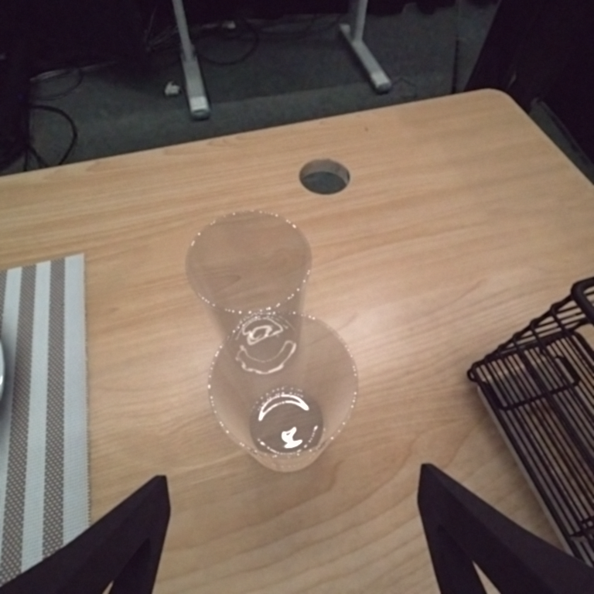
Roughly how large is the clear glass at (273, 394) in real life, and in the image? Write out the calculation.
Physical size ≈ 6.2 cm
Edge pixels: (232, 439), (334, 330)
Size in pixels = √((334 - 232)² + (439 - 330)²) = 149 px
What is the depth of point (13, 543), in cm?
21.3
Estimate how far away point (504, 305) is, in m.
0.296
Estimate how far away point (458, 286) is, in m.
0.304
